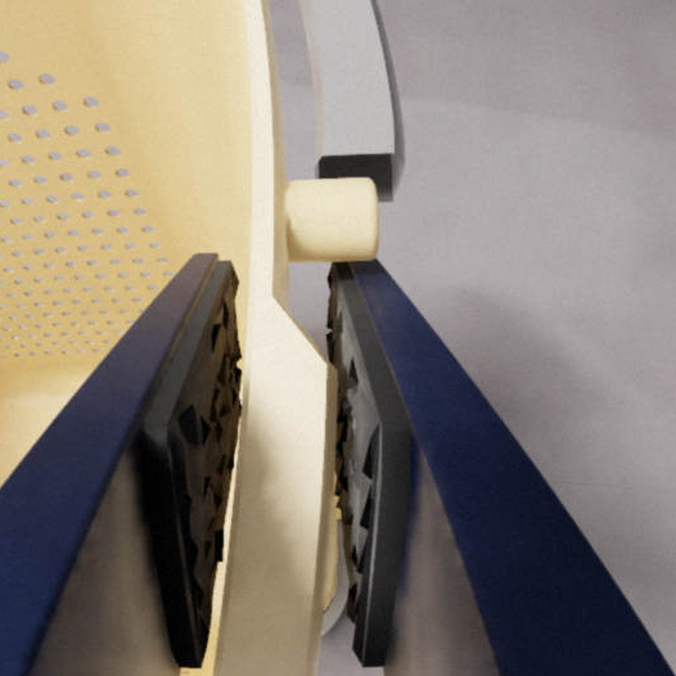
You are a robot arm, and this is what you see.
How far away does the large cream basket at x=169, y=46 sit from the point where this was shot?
15.3 centimetres
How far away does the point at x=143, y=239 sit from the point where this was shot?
25.2 centimetres
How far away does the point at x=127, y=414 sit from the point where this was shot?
3.9 centimetres
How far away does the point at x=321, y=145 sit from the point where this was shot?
7.0 centimetres
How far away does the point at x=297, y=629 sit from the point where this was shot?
4.9 centimetres
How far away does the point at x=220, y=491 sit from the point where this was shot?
6.2 centimetres
